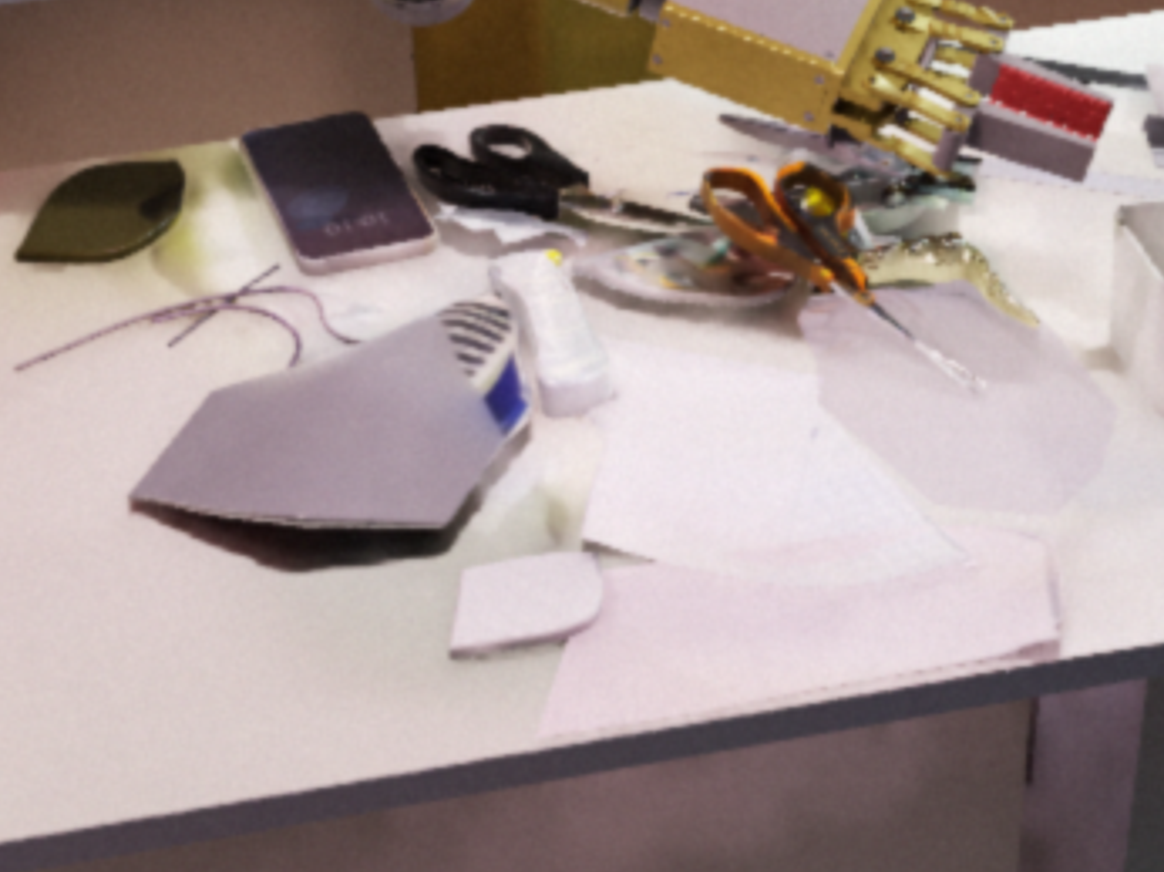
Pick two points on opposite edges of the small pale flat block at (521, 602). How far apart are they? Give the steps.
Actual size ≈ 6.9 cm
Edges: (454, 613), (601, 591)
Size in pixels = √((601 - 454)² + (613 - 591)²) = 149 px
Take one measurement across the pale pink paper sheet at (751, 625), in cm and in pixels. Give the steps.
Actual size ≈ 23.8 cm
Edges: (562, 655), (1062, 578)
Size in pixels = √((1062 - 562)² + (655 - 578)²) = 506 px
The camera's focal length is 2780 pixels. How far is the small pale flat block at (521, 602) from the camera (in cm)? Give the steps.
Depth = focal length × actual size / size in pixels = 2780 × 6.9 / 149 = 128.7 cm
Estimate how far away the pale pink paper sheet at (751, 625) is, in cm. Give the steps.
Depth = focal length × actual size / size in pixels = 2780 × 23.8 / 506 = 130.8 cm
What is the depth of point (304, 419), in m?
1.384
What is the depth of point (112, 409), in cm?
145.6
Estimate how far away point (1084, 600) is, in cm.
128.6
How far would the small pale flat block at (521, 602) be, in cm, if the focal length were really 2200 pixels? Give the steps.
Depth = focal length × actual size / size in pixels = 2200 × 6.9 / 149 = 101.9 cm
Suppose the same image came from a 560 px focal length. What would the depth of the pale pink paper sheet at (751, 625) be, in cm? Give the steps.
Depth = focal length × actual size / size in pixels = 560 × 23.8 / 506 = 26.3 cm
